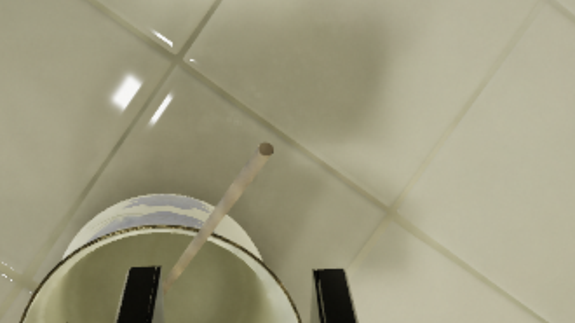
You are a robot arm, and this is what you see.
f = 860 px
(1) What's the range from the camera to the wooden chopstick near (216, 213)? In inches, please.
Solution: 9.2 in
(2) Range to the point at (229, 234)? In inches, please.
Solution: 11.4 in
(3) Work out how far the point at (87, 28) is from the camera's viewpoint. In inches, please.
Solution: 13.4 in
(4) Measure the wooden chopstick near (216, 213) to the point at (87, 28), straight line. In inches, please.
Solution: 5.6 in
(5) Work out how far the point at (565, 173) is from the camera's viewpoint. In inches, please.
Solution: 14.9 in
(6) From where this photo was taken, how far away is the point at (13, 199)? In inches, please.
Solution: 13.6 in
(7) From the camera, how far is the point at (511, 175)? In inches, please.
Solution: 14.8 in
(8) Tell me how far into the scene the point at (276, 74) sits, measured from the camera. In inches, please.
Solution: 14.0 in
